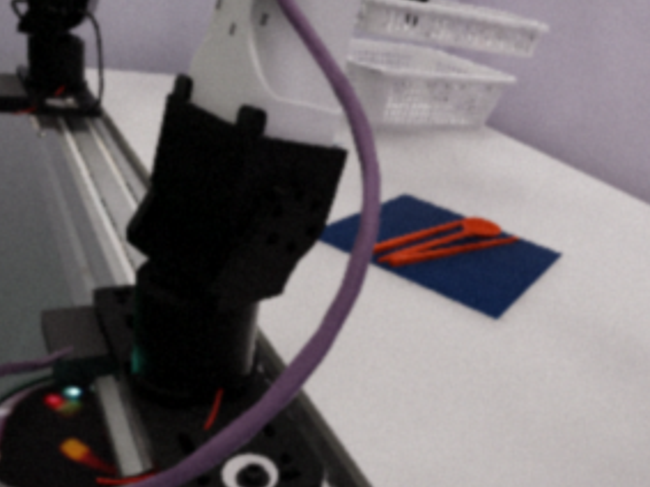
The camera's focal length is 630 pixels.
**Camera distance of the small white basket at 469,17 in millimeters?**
746 mm

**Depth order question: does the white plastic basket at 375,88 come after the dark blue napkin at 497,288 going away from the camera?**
yes

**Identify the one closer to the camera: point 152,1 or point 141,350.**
point 141,350

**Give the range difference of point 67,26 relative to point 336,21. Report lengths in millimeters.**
481 mm

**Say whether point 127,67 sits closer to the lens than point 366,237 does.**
no

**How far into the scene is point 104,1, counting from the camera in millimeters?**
1083 mm

